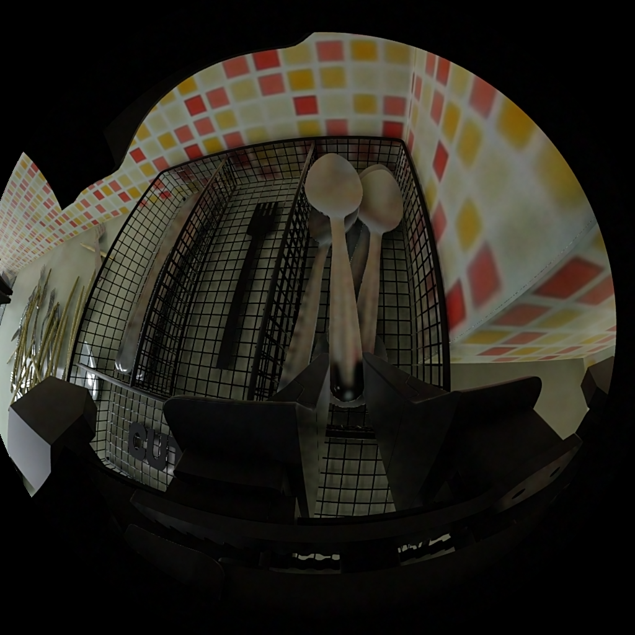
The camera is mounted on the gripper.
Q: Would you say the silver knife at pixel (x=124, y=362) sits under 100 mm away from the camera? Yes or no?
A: no
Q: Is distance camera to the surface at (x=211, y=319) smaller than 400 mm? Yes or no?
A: yes
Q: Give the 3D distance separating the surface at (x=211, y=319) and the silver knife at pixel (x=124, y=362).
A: approx. 88 mm
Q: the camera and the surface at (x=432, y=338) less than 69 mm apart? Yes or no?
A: no
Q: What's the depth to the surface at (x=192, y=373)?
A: approx. 148 mm
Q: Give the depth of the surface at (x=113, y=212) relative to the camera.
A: approx. 244 mm
